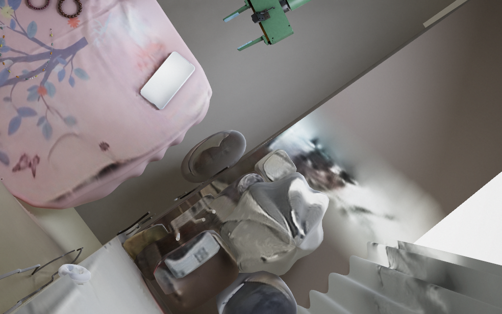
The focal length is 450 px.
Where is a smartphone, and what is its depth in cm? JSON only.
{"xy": [168, 69], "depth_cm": 124.6}
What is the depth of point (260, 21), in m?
1.248
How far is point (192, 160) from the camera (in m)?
1.254
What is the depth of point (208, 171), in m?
1.233
